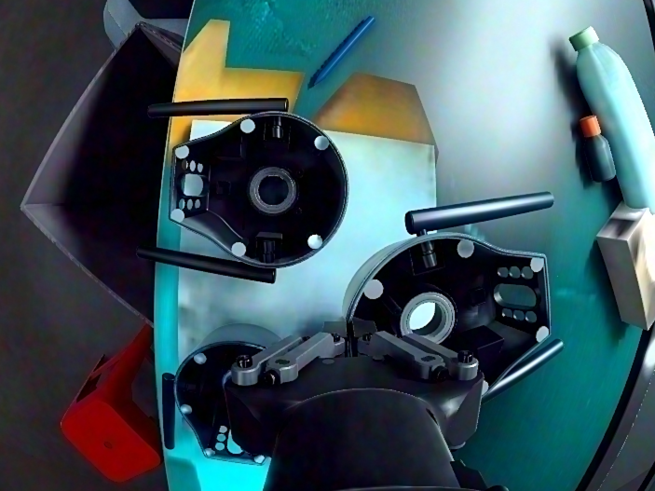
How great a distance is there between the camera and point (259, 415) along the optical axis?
0.100m

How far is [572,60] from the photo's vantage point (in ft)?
1.200

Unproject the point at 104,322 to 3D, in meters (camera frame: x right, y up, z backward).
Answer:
(-0.781, -0.286, -1.038)

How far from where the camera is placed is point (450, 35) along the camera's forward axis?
339 millimetres

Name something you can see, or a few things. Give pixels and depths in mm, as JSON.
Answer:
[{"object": "small bottle", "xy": [600, 166], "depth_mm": 358}, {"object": "pale blue bottle", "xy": [636, 172], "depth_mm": 339}, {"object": "blue pen", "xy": [362, 28], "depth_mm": 316}, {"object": "small box", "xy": [623, 254], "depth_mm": 364}]

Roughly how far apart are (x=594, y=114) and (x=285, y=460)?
1.732ft

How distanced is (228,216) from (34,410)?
1594mm

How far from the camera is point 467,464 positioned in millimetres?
427

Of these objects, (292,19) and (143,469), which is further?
(143,469)

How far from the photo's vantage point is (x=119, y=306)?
1039mm

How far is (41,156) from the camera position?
923 millimetres

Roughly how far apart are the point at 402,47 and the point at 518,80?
0.528ft

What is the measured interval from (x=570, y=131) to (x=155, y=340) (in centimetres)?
58.2

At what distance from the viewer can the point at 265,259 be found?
280 millimetres

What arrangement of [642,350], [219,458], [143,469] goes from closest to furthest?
[219,458], [642,350], [143,469]

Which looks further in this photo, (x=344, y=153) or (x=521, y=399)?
(x=521, y=399)

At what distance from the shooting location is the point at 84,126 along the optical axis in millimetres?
469

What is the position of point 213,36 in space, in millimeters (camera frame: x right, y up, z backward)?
(-119, 217, -305)
